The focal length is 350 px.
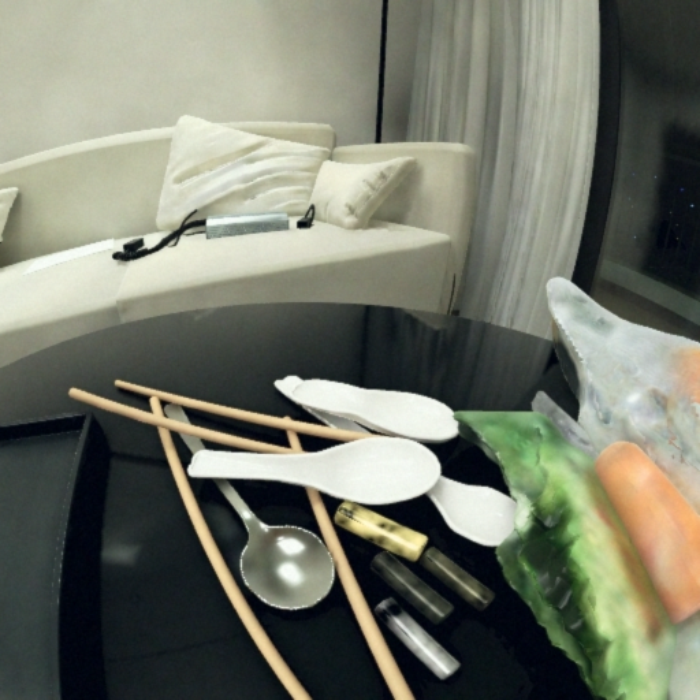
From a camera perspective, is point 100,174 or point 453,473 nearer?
point 453,473

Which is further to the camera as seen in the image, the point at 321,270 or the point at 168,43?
the point at 168,43

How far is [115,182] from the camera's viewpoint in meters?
0.902

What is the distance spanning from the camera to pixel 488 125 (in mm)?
1069

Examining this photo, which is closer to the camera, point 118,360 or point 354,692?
point 354,692

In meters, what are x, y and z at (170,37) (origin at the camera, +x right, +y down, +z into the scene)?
(-0.684, -1.189, 0.830)

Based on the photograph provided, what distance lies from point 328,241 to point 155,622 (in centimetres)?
76.1

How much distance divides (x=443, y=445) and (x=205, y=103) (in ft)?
4.761

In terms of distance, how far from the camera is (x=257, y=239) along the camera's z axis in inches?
31.72

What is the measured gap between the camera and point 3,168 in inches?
25.69

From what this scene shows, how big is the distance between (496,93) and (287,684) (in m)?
1.542

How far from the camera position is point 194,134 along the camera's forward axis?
88.0 cm

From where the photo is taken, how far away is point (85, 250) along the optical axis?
2.747ft

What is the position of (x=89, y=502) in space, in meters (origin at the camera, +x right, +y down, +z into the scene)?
(-0.148, 0.087, 0.148)

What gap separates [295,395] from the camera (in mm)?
237

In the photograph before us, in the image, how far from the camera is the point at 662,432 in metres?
0.141

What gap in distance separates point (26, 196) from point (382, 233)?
1.195 metres
